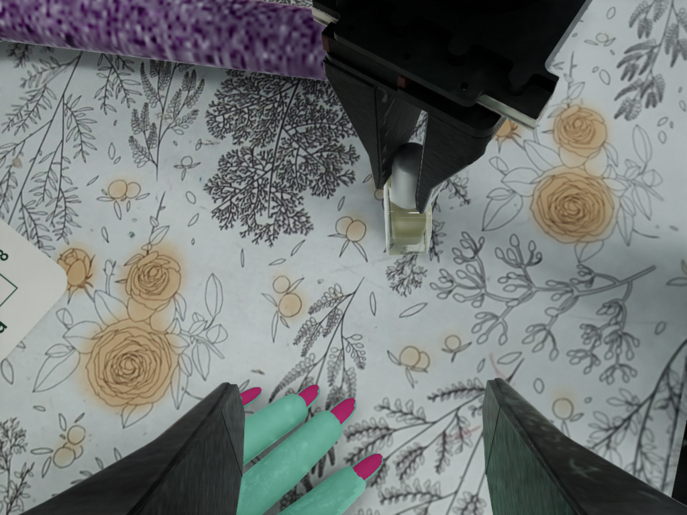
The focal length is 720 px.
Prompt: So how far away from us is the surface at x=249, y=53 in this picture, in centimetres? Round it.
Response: 36 cm.

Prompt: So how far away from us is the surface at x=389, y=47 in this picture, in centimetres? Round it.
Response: 22 cm.

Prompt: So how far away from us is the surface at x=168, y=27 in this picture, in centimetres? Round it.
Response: 35 cm.

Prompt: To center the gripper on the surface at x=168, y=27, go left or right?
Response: Left.

